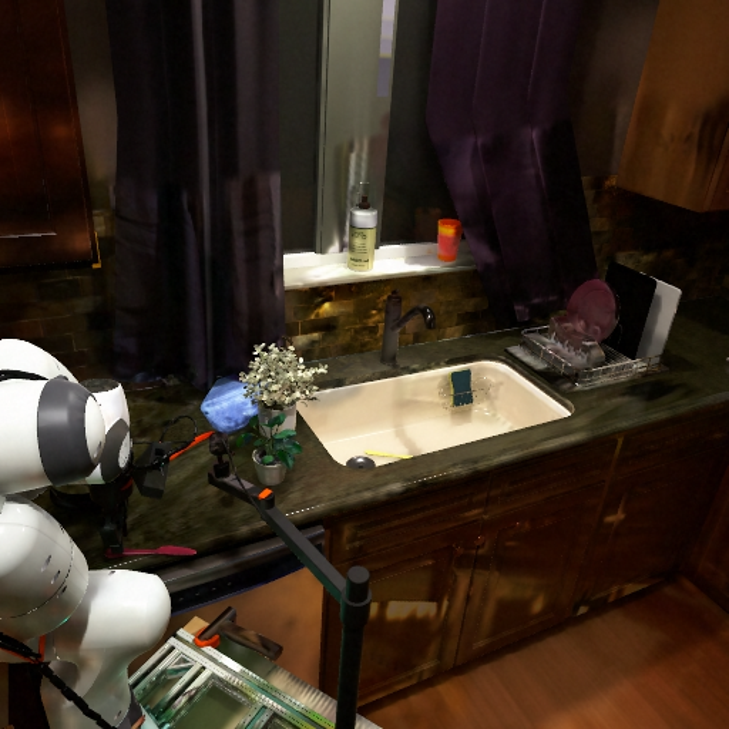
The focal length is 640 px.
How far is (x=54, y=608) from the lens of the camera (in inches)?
26.92

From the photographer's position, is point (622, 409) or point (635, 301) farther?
point (635, 301)

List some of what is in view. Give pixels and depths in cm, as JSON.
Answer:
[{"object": "soap bottle", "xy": [366, 242], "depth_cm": 189.5}, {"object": "green plant", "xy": [275, 464], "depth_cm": 142.7}, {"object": "pink plastic knife", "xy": [168, 550], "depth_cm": 125.0}, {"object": "curtain", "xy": [514, 111], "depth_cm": 184.6}, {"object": "dish rack", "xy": [604, 366], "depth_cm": 193.6}]

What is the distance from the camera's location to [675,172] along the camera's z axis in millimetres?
1996

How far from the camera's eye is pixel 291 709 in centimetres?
109.5

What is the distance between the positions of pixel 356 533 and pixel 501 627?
0.79 m

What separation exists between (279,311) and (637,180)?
1.28m

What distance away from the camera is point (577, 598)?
213.4 cm

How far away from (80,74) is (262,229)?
52.7 cm

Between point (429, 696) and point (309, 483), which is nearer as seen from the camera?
point (309, 483)

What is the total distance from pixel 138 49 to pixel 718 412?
6.205 feet

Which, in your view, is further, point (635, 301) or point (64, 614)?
point (635, 301)

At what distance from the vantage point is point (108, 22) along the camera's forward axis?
134.2 cm

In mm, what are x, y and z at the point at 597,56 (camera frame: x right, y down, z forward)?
(709, -939, 1946)

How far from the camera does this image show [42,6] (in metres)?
0.98

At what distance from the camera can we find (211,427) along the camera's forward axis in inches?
64.34

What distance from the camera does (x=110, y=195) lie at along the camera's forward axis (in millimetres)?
1519

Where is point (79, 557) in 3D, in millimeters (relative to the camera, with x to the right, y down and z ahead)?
(-321, 217, 717)
